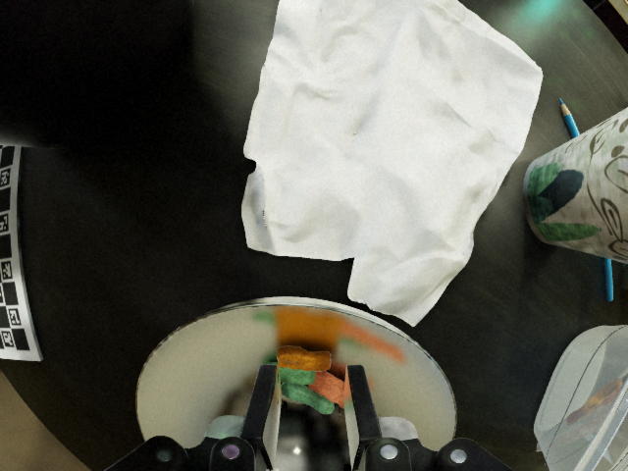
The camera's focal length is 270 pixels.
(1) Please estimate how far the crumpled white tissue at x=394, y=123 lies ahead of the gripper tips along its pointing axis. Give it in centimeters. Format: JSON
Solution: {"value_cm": 4.2}
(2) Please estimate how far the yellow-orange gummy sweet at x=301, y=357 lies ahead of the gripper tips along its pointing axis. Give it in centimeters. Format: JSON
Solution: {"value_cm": 1.9}
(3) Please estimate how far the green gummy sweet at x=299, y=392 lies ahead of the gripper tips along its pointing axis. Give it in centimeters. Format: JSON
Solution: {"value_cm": 1.7}
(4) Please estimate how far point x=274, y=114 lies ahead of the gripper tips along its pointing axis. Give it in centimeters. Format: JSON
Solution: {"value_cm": 5.3}
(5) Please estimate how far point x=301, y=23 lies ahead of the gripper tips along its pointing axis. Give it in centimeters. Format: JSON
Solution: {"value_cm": 6.3}
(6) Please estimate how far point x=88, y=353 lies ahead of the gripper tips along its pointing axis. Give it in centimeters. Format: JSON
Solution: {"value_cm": 2.6}
